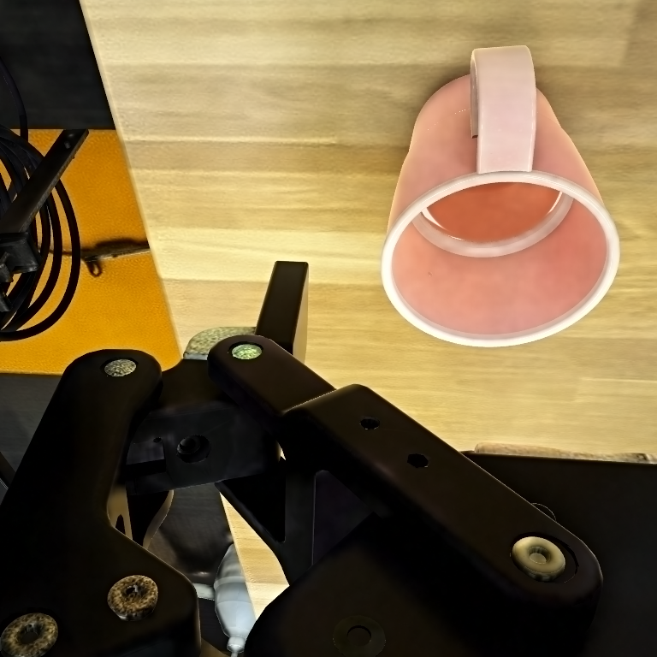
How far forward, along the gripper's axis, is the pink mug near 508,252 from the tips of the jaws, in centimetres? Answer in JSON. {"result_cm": 6.5}
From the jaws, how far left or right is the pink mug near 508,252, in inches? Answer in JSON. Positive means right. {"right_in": 0.6}
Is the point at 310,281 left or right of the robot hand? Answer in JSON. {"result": "left"}
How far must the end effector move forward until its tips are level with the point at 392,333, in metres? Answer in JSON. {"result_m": 0.121}
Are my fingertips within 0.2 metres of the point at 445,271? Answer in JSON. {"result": true}
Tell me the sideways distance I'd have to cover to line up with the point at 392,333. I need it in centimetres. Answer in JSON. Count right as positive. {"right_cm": -1.9}
